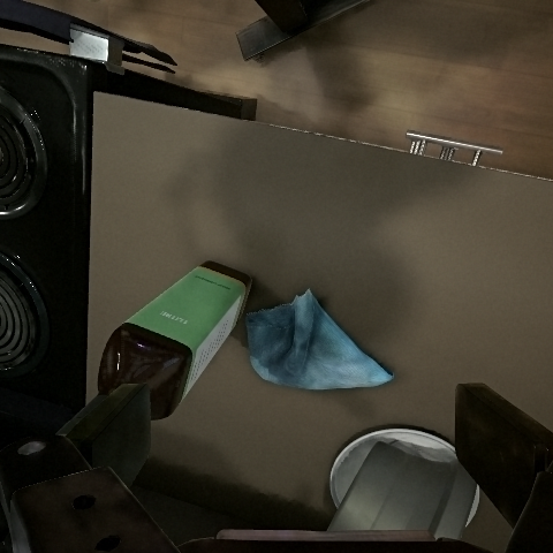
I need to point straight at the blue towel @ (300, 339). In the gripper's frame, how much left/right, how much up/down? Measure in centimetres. Move the gripper 2 cm right and 8 cm down.
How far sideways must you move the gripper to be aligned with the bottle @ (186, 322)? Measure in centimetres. 9 cm left, approximately.
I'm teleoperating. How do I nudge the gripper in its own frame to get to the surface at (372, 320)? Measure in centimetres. Using the gripper's own axes, the move from the fingertips to the surface at (372, 320) is 12 cm right, 5 cm down and 41 cm forward.
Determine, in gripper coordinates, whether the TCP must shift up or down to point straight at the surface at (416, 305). In the end effector's frame, the vertical direction toward the surface at (416, 305) is down.
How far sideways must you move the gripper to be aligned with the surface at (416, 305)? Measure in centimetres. 17 cm right, approximately.
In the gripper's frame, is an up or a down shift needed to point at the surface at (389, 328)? For pointing at the surface at (389, 328), the required vertical shift in the tool frame is down.
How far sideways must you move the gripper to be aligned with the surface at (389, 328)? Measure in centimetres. 14 cm right, approximately.
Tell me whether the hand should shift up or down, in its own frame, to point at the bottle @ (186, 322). Go down.
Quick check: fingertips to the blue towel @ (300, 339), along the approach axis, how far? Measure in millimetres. 412 mm along the approach axis.
